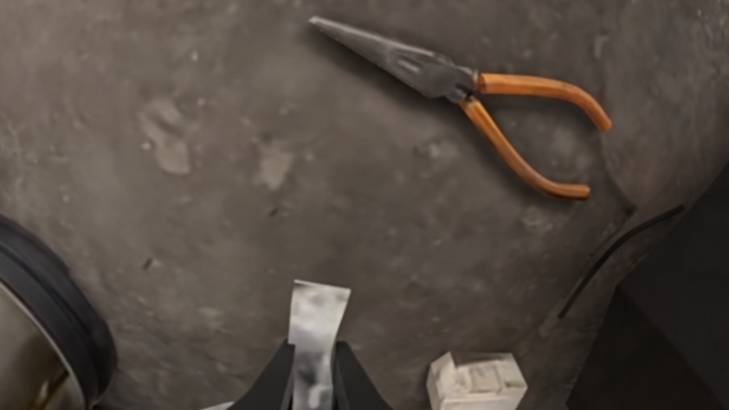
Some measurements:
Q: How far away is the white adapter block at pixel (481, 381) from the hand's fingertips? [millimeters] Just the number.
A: 145
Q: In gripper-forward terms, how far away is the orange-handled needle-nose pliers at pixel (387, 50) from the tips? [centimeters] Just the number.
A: 8.0
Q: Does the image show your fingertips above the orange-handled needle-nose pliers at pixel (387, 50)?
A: no
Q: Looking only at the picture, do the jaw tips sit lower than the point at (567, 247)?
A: yes
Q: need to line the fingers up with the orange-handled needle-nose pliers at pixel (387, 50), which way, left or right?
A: right
